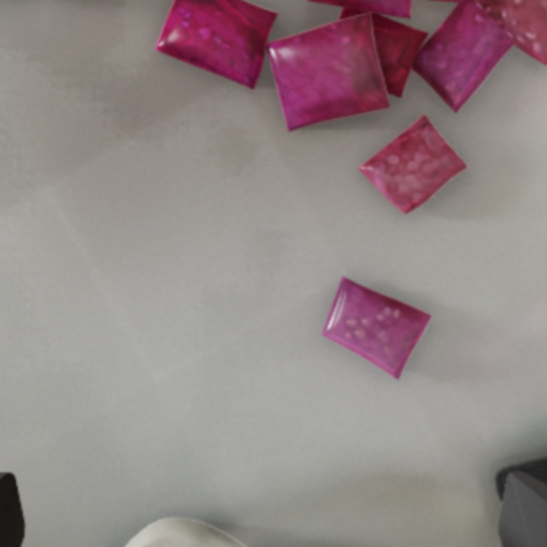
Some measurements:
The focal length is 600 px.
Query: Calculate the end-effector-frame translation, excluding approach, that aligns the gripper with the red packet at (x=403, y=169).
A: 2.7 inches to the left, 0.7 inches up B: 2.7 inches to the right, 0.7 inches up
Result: B
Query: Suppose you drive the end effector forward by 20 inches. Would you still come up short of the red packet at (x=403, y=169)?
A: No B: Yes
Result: A
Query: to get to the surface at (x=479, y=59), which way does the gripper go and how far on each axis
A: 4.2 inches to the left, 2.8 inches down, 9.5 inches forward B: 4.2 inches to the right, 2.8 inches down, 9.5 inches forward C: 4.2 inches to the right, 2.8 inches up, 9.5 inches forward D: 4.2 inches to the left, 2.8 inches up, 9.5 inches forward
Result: C
